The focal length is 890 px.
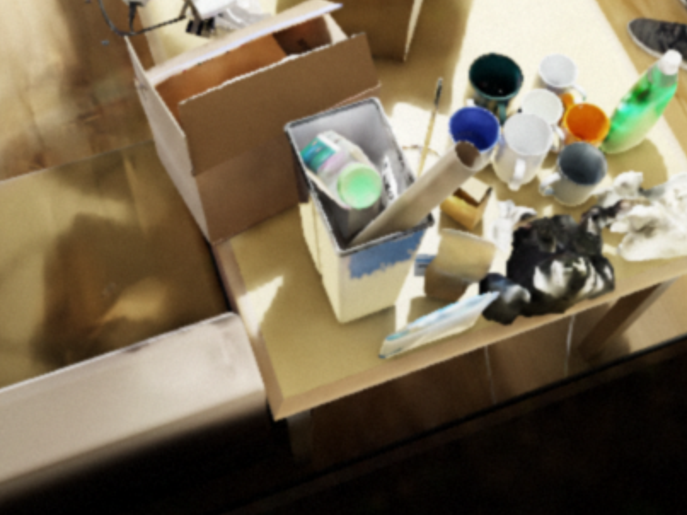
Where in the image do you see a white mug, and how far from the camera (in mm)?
(558, 74), 1709 mm

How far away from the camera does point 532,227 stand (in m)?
1.539

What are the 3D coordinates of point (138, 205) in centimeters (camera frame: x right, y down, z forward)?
(-43.9, -11.2, 192.4)

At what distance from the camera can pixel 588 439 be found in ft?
7.471

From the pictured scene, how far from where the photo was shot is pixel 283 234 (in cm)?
159.2

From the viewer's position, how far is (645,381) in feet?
7.677

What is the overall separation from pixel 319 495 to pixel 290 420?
58.1 cm

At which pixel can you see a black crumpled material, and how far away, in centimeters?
[559,273], 135.3 centimeters

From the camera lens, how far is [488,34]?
177.5cm

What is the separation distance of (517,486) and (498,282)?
38.55 inches

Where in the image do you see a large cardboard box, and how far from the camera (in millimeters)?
(229, 96), 1298 millimeters

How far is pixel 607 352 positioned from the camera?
92.11 inches

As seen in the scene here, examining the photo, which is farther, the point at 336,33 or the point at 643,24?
the point at 643,24

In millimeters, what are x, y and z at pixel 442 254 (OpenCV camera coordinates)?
(157, -4, 1399)

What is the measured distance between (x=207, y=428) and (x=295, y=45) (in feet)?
2.145

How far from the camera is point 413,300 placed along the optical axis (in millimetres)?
1551

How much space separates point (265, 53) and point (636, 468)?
1.447 meters

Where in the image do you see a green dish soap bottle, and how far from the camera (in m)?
(636, 121), 1.557 m

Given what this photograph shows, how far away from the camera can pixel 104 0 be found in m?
2.722

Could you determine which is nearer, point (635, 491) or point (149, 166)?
point (149, 166)

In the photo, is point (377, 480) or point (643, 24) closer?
point (377, 480)
